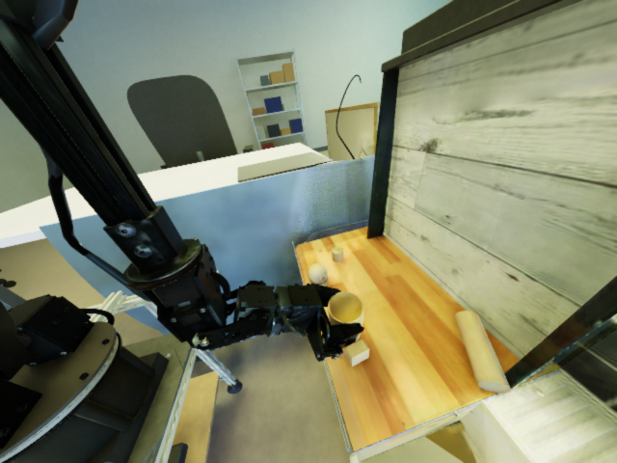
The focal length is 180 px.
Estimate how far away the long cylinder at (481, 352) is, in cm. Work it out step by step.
True size ≈ 3.1 cm
Endpoints: (469, 358), (492, 348)
Size in pixels = sqrt((492 - 469)^2 + (358 - 348)^2) = 25 px
Depth = focal length * true size / size in pixels = 180 * 3.1 / 25 = 22.3 cm
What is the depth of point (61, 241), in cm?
45.5
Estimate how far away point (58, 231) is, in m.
0.447
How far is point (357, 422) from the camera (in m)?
0.215
